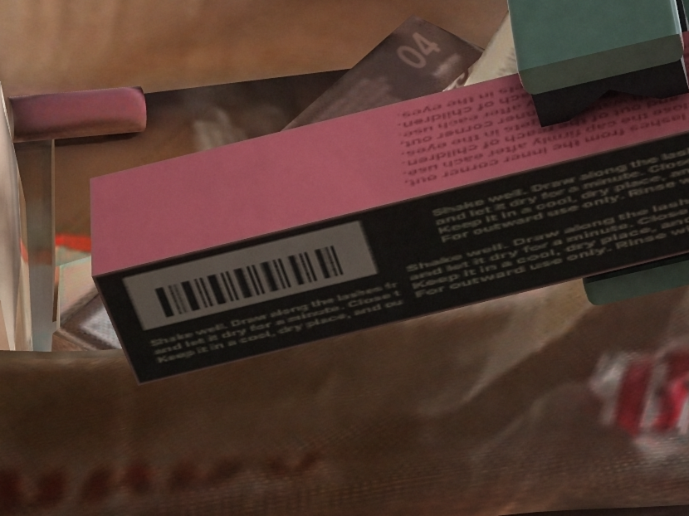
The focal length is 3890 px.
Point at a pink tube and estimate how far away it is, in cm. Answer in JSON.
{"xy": [120, 104], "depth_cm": 91.3}
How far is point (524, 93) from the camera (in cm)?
54.8
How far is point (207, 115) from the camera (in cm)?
93.0
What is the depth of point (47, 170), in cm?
93.4
